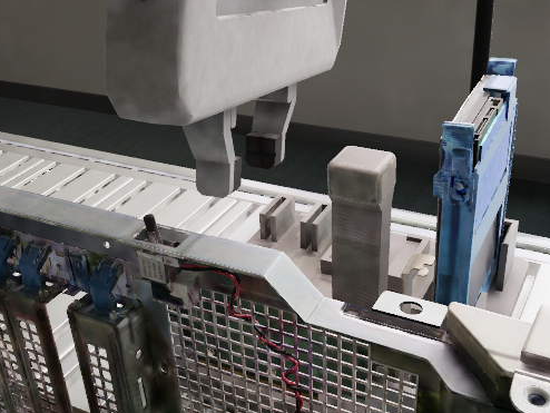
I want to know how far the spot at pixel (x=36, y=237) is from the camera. 0.335 metres
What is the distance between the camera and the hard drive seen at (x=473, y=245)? 0.433 metres
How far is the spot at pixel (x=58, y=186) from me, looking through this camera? 0.724 metres
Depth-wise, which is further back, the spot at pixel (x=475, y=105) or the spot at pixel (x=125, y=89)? The spot at pixel (x=475, y=105)
